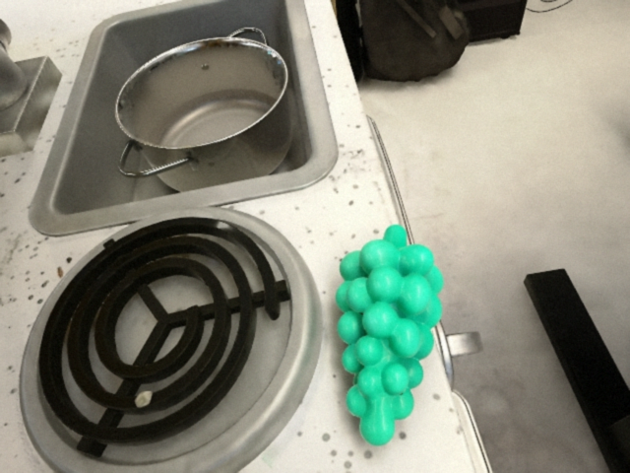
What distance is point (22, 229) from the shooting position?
0.832ft

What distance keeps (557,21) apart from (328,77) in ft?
4.216

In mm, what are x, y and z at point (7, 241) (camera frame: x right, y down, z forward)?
(-175, 3, 249)

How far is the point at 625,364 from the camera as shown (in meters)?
0.695

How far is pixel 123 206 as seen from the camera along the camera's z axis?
24.9 cm

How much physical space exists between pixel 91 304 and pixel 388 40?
1.029 meters

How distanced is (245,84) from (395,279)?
0.288 m

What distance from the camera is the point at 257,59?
0.358 meters

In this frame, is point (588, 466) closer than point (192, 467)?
No

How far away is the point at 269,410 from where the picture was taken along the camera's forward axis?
16.3cm

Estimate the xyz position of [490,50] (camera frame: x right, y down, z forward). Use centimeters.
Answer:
(49.0, -51.8, 121.9)

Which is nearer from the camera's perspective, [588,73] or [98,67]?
[98,67]

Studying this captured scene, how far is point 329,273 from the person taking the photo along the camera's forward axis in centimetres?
20.7

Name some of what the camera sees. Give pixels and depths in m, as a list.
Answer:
- metal pot (242, 106): 0.397 m

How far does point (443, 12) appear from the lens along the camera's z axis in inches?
39.10

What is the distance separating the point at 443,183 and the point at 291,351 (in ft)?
2.810

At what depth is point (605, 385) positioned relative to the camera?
64.8 centimetres

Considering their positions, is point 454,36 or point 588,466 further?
point 454,36
